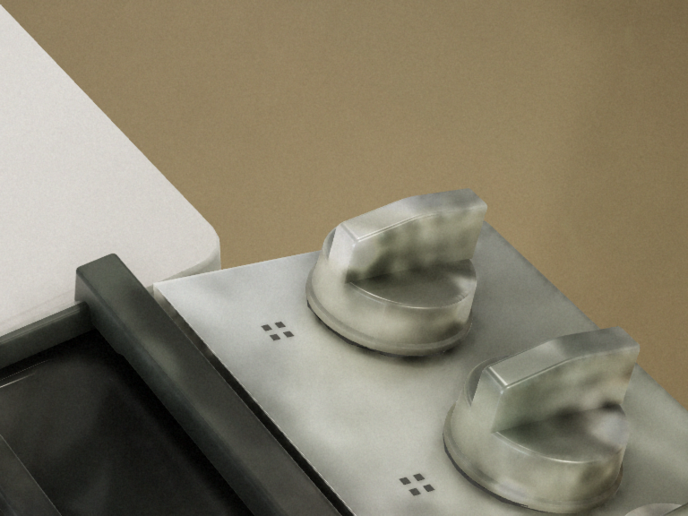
7.4 centimeters of clearance, enough for the range knob located at (408, 273)?
yes
camera to the stove grate located at (98, 290) distance pls
68.0 centimeters from the camera.
What is the distance between the camera and the range knob located at (408, 273)?
Estimated at 70.9 centimeters.
